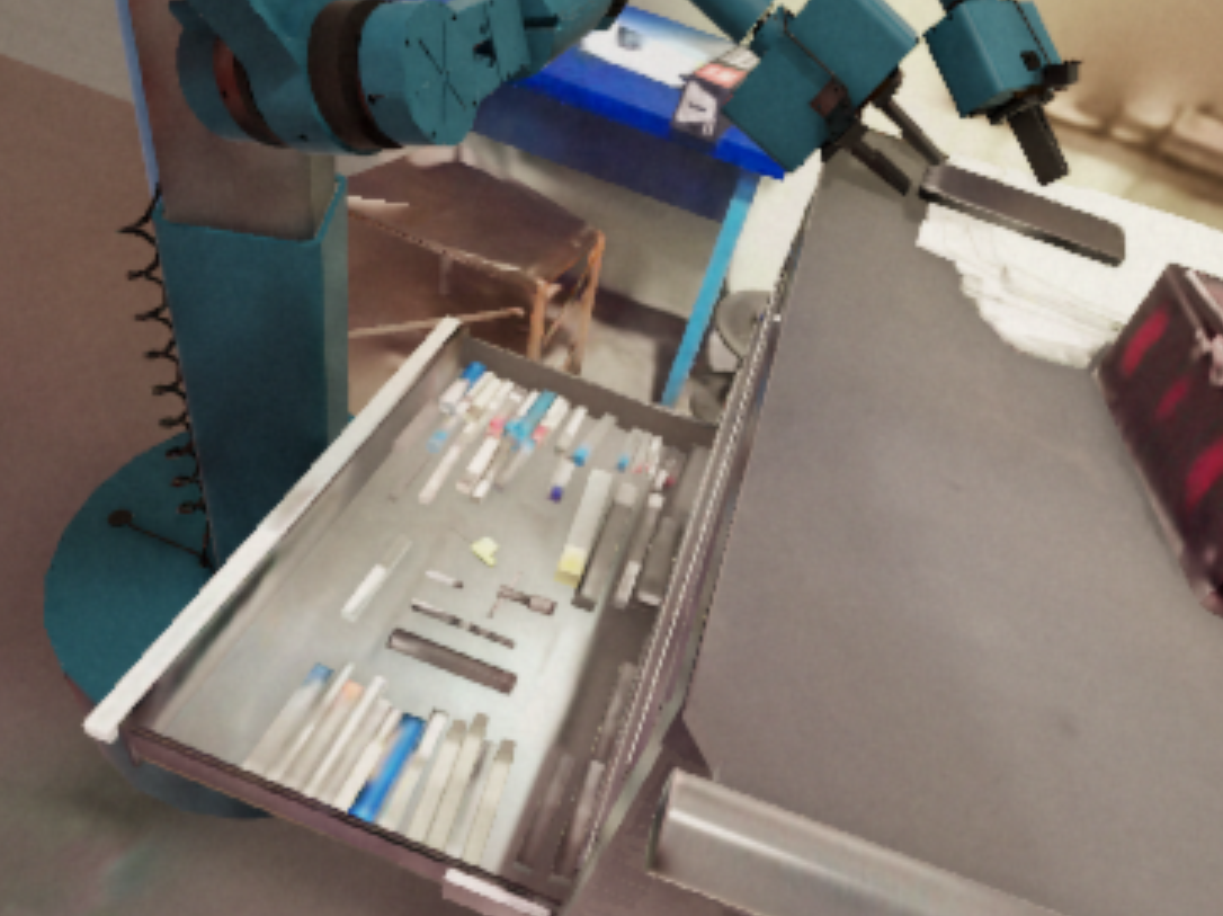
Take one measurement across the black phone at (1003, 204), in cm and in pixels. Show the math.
Actual size ≈ 17.1 cm
Opposite edges: (923, 176), (1124, 248)
Apparent size = √((1124 − 923)² + (248 − 176)²) = 214 px
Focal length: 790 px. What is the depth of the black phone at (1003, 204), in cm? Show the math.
Depth = focal length × actual size ÷ apparent size = 790 × 17.1 ÷ 214 = 63.1 cm
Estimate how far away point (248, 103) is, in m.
0.429
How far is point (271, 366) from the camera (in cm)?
81.0
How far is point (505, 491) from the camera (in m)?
0.922
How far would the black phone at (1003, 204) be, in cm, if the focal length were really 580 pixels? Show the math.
Depth = focal length × actual size ÷ apparent size = 580 × 17.1 ÷ 214 = 46.3 cm
